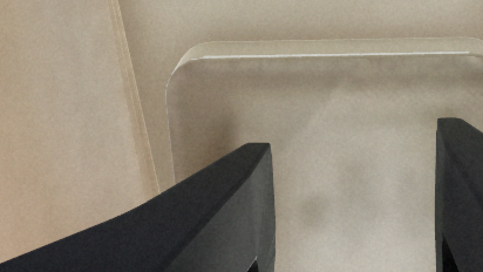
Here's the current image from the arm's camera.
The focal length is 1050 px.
[request] How far left or right should I steer the arm to line up with the surface at 82,11?
[reply] Left by 1.4 inches
[request] to point at the surface at 361,80 how must the gripper move in left right and up down
[reply] Right by 0.0 inches and up by 0.2 inches
[request] How far past the fingertips, in the pointing direction, is the surface at 82,11?
[reply] 0.8 inches
